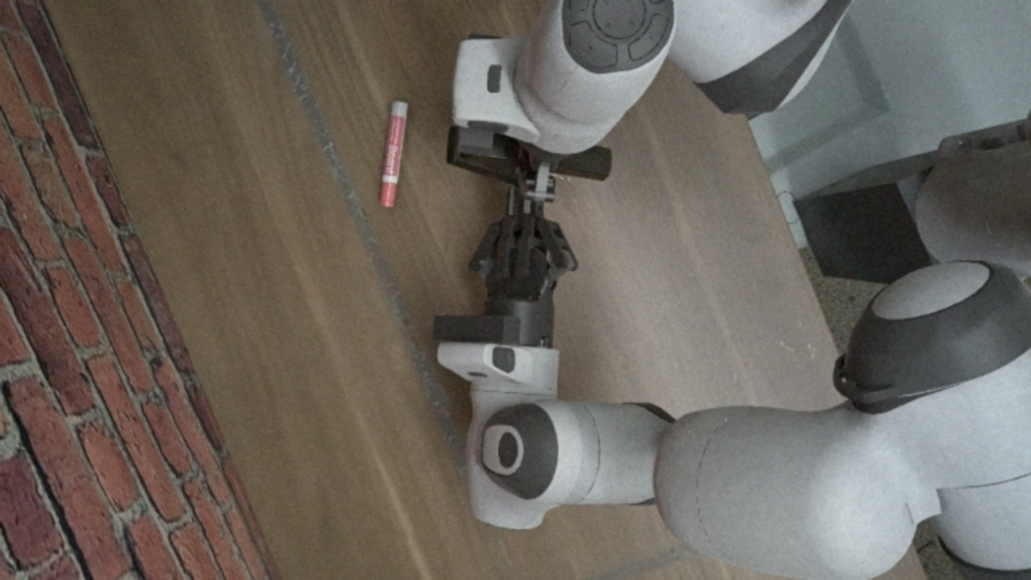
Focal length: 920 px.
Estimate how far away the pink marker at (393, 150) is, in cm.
106.8
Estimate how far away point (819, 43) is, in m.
0.60
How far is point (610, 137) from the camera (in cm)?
108.4
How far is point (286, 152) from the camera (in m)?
1.11
